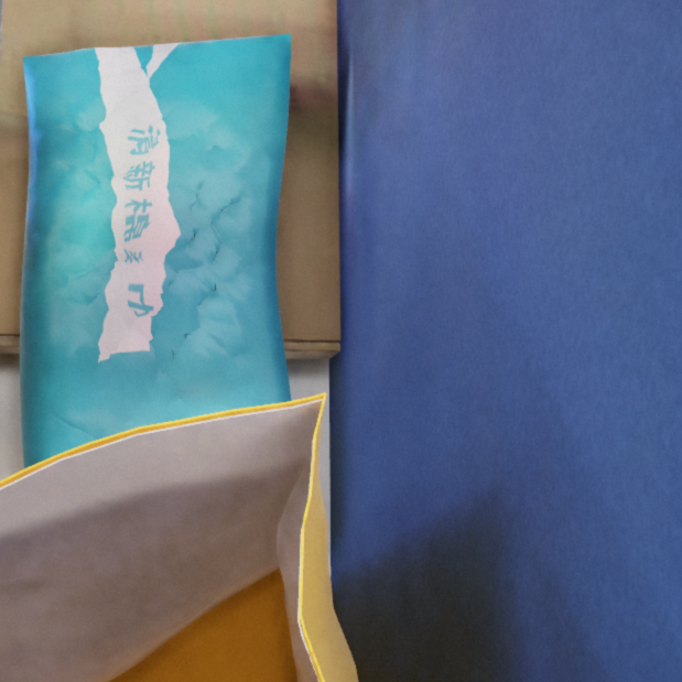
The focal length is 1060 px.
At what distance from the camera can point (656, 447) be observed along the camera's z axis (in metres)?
0.203

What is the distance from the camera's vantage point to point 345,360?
496mm

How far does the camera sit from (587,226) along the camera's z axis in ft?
0.767

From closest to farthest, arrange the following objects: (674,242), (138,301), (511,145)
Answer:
(674,242), (511,145), (138,301)

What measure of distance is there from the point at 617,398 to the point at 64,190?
302 mm

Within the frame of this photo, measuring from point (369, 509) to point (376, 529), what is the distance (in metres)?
0.014

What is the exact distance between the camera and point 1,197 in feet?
1.596

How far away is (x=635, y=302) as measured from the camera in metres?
0.212

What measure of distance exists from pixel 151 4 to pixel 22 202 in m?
0.118

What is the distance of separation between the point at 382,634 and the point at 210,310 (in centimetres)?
14.7

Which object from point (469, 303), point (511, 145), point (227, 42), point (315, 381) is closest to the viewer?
point (511, 145)

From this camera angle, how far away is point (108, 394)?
1.436 feet

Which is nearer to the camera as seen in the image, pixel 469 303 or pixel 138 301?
pixel 469 303

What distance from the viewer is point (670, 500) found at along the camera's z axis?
198 mm

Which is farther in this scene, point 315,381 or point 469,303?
point 315,381

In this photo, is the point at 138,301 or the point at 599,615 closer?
the point at 599,615

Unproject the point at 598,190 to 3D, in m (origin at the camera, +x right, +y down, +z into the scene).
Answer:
(0.056, -0.033, 0.228)

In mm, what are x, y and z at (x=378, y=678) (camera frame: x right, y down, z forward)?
(14, 130, 420)

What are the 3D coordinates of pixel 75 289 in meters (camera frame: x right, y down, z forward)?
(-0.113, -0.022, 0.445)

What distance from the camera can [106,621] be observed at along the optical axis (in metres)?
0.353

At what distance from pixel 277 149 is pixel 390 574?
0.631ft

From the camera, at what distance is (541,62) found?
26.1cm

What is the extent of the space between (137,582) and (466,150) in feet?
0.553
